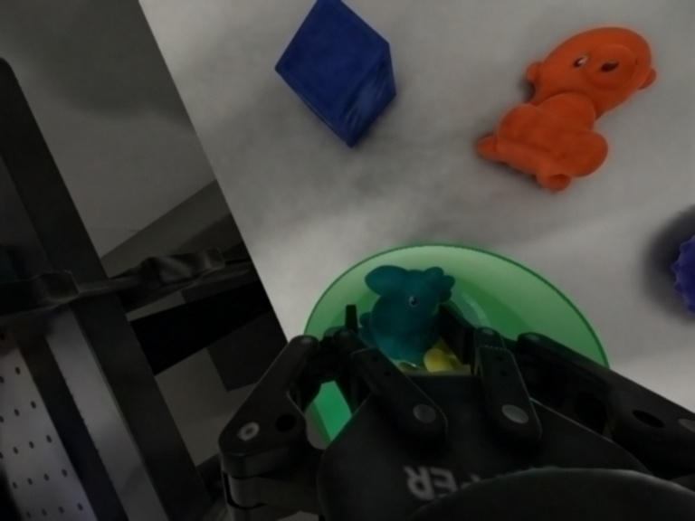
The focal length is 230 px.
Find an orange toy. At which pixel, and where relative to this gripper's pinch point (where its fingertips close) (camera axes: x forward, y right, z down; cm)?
(582,73), offset (-3.9, 9.4, -14.1)

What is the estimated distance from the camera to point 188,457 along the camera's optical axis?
0.176m

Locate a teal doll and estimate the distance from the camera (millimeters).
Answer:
[399, 310], 148 millimeters

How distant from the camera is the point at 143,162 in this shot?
82.9cm

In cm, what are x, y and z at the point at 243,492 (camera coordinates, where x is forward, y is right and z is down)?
(6.2, -2.7, 6.1)

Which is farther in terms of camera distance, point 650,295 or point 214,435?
point 214,435

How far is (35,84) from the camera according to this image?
49.5 cm

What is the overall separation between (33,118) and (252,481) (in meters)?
0.293

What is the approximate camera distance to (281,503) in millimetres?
62

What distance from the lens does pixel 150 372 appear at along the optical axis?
0.177 meters

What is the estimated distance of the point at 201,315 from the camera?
347 millimetres

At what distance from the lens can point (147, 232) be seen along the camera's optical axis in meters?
1.287

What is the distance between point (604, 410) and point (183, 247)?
149.6cm

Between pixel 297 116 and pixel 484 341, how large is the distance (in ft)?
0.731

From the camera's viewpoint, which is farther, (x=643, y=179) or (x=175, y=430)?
(x=175, y=430)

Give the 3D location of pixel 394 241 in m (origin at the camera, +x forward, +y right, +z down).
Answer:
(0.199, 0.040, -0.016)

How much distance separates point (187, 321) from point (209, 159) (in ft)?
0.729

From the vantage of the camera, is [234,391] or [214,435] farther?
[214,435]

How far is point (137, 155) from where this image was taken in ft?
2.579

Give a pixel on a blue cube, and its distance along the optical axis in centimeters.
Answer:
[345,80], 14.4 centimeters
